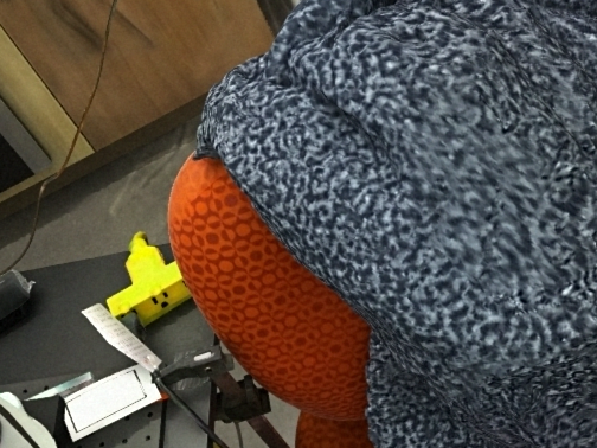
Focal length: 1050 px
Prompt: Work out which of the blanket located at 579,395 and the spot at pixel 296,373 is closer to the camera.
Response: The blanket located at 579,395.

Prompt: Is it the spot at pixel 66,142 or the spot at pixel 256,394 that's closer to the camera?
Response: The spot at pixel 256,394.

Prompt: Which is further off, the spot at pixel 391,269 or the spot at pixel 70,353?
Response: The spot at pixel 70,353.

Prompt: Hey, which is nearer the camera, the spot at pixel 325,46 or the spot at pixel 119,208?
Response: The spot at pixel 325,46.

Prompt: What's the 3D distance the spot at pixel 256,394 to the blanket located at 579,395?
Response: Approximately 0.363m.

